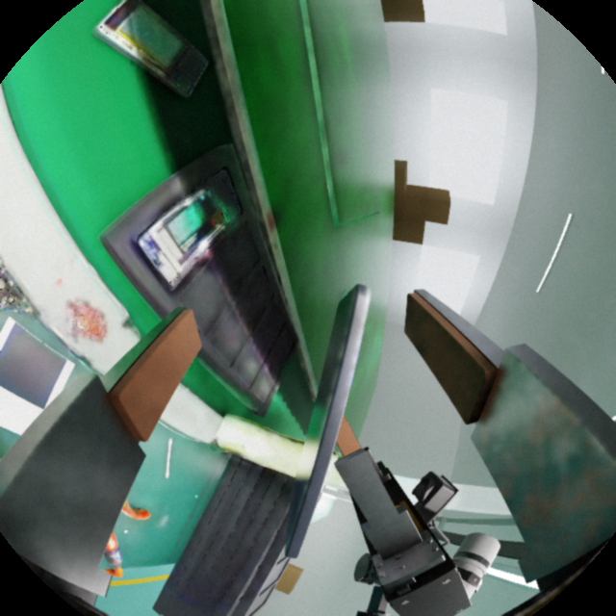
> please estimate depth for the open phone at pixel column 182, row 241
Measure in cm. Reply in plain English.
That's 28.5 centimeters.
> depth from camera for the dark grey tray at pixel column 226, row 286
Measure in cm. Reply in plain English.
39.3 centimeters from the camera.
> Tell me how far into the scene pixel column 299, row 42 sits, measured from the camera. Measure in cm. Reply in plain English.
About 38.0 centimeters from the camera.
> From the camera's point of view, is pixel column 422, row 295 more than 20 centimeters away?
Nope.
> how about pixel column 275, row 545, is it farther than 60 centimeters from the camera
Nope.
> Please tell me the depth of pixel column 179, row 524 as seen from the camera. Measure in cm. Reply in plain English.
Somewhere near 32.9 centimeters.
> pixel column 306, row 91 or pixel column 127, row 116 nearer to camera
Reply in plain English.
Pixel column 127, row 116, by the look of it.
